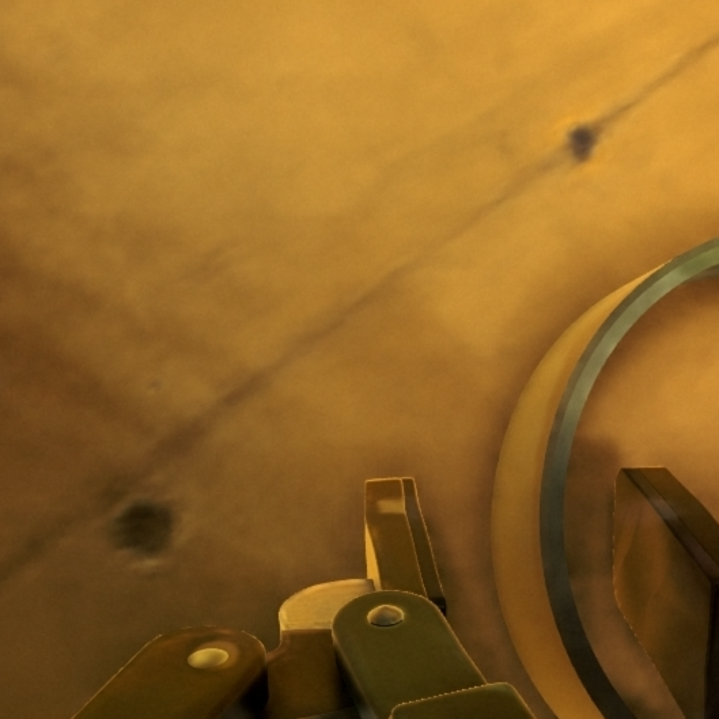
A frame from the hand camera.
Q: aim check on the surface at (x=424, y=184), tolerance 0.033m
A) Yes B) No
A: B
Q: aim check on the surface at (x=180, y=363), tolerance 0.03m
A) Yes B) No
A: B
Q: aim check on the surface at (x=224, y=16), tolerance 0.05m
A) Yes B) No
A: B
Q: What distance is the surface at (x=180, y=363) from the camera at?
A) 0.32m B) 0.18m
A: B
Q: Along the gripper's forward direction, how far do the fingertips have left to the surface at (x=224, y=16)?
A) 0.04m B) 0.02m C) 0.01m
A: A
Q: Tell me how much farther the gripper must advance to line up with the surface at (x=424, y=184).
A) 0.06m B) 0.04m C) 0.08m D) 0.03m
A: D
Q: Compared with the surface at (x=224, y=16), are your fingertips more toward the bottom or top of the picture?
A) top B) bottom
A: B
